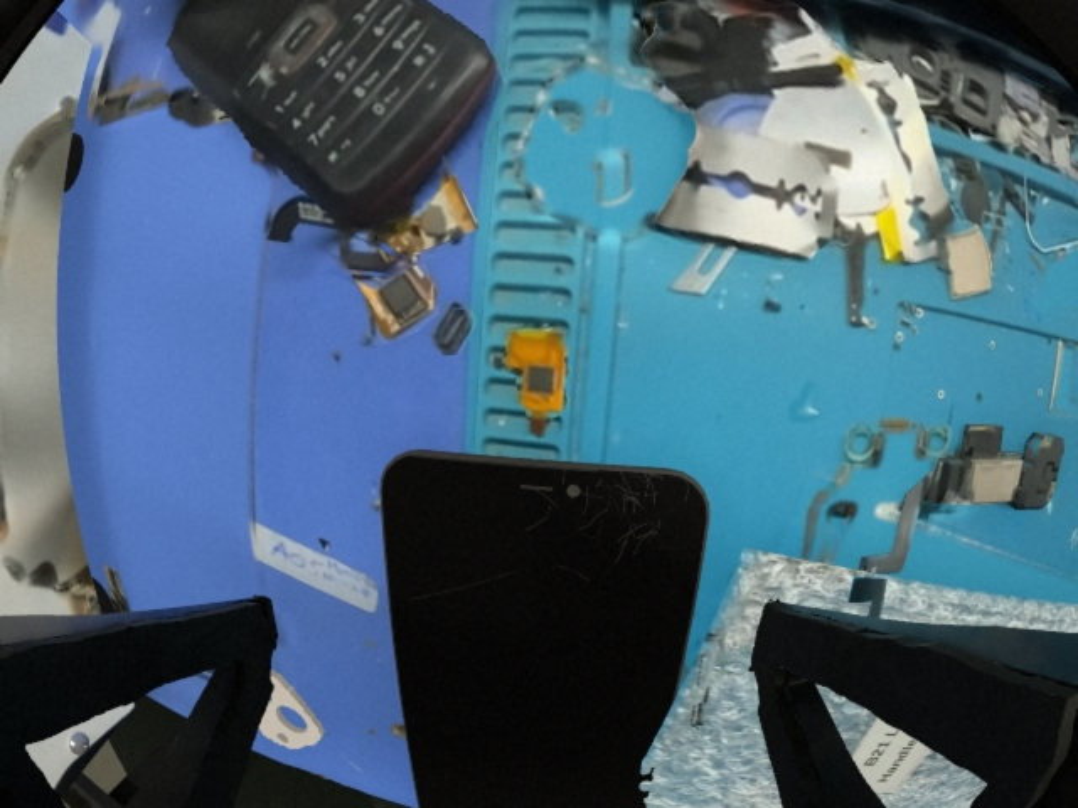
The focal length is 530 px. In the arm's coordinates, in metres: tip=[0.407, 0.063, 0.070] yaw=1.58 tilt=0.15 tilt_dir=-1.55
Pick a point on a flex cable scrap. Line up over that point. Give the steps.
Flex cable scrap: at (388, 295)
Spot straight below the gripper: (532, 575)
Gap right in the picture ≈ -0.032 m
Gap up in the picture ≈ 0.060 m
Picture right, in the arm's axes = (cos(yaw), sin(yaw)) = (cos(1.58), sin(1.58)) = (-0.009, 1.000)
Picture up, in the arm's axes = (-sin(yaw), cos(yaw)) = (-1.000, -0.009)
Move = gap right · picture right + gap up · picture up = -0.032 · (-0.009, 1.000) + 0.060 · (-1.000, -0.009) = (-0.060, -0.033) m
Goal = tip + move = (0.407, 0.063) + (-0.060, -0.033) = (0.347, 0.030) m
Length of the move = √((-0.060)² + (-0.033)²) = 0.068 m
Lined up before the move (within 0.02 m)? 0.068 ≥ 0.02, so no
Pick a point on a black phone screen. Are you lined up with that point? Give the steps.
Black phone screen: at (534, 677)
Spot straight below the gripper: (532, 575)
Gap right in the picture ≈ 0.000 m
Gap up in the picture ≈ -0.029 m
Picture right, in the arm's axes = (cos(yaw), sin(yaw)) = (cos(1.58), sin(1.58)) = (-0.009, 1.000)
Picture up, in the arm's axes = (-sin(yaw), cos(yaw)) = (-1.000, -0.009)
Move = gap right · picture right + gap up · picture up = 0.000 · (-0.009, 1.000) + (-0.029) · (-1.000, -0.009) = (0.029, 0.000) m
Goal = tip + move = (0.407, 0.063) + (0.029, 0.000) = (0.436, 0.063) m
Length of the move = √(0.029² + 0.000²) = 0.029 m
Lined up (within 0.02 m)? 0.029 ≥ 0.02, so no
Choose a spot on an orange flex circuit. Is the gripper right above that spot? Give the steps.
Orange flex circuit: at (546, 377)
Spot straight below the gripper: (532, 575)
Gap right in the picture ≈ 0.002 m
Gap up in the picture ≈ 0.043 m
Picture right, in the arm's axes = (cos(yaw), sin(yaw)) = (cos(1.58), sin(1.58)) = (-0.009, 1.000)
Picture up, in the arm's axes = (-sin(yaw), cos(yaw)) = (-1.000, -0.009)
Move = gap right · picture right + gap up · picture up = 0.002 · (-0.009, 1.000) + 0.043 · (-1.000, -0.009) = (-0.043, 0.002) m
Goal = tip + move = (0.407, 0.063) + (-0.043, 0.002) = (0.364, 0.065) m
Length of the move = √((-0.043)² + 0.002²) = 0.043 m
Lined up (within 0.02 m)? 0.043 ≥ 0.02, so no
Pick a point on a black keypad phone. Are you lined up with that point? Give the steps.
Black keypad phone: at (371, 162)
Spot straight below the gripper: (532, 575)
Gap right in the picture ≈ -0.032 m
Gap up in the picture ≈ 0.087 m
Picture right, in the arm's axes = (cos(yaw), sin(yaw)) = (cos(1.58), sin(1.58)) = (-0.009, 1.000)
Picture up, in the arm's axes = (-sin(yaw), cos(yaw)) = (-1.000, -0.009)
Move = gap right · picture right + gap up · picture up = -0.032 · (-0.009, 1.000) + 0.087 · (-1.000, -0.009) = (-0.087, -0.033) m
Goal = tip + move = (0.407, 0.063) + (-0.087, -0.033) = (0.320, 0.030) m
Length of the move = √((-0.087)² + (-0.033)²) = 0.093 m
Lined up (within 0.02 m)? 0.093 ≥ 0.02, so no
